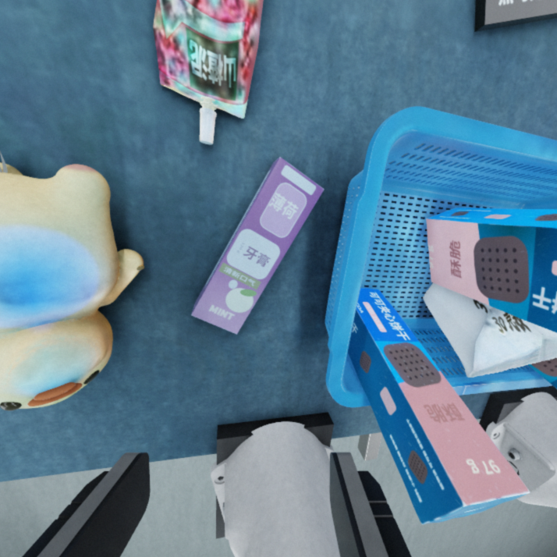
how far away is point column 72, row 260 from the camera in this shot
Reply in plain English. 17.6 centimetres.
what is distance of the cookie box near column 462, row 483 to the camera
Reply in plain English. It's 14.8 centimetres away.
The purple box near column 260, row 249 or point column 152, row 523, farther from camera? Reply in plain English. Point column 152, row 523, I'd say.
